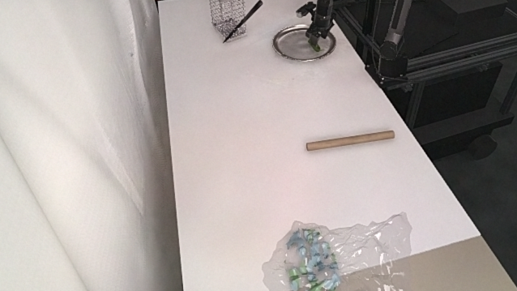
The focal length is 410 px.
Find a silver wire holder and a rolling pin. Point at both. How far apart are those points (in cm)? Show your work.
Silver wire holder: at (228, 25), depth ≈ 182.3 cm
Rolling pin: at (350, 139), depth ≈ 127.8 cm
Gap across the image ≈ 63.9 cm
Depth gap = 182.3 - 127.8 = 54.5 cm
Distance = sqrt(gap across the image^2 + depth gap^2) = sqrt(63.9^2 + 54.5^2) = 84.0 cm
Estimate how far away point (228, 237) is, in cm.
107.2
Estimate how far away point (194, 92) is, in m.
1.498
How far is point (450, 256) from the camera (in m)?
1.023
